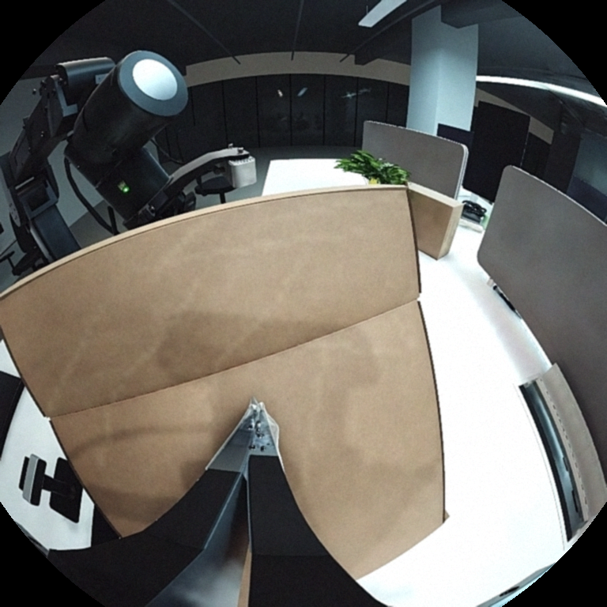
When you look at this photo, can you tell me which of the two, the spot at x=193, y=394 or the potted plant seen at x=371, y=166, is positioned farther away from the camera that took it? potted plant seen at x=371, y=166
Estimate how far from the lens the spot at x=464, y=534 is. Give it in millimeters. 191
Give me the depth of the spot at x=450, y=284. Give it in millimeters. 591
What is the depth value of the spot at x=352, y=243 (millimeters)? 96
